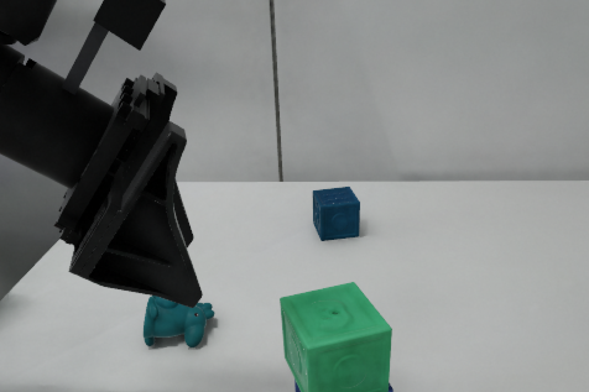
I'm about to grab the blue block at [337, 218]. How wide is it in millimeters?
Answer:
66
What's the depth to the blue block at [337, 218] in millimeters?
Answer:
707
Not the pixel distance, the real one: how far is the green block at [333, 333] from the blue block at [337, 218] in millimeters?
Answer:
412
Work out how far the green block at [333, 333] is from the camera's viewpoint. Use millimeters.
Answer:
313
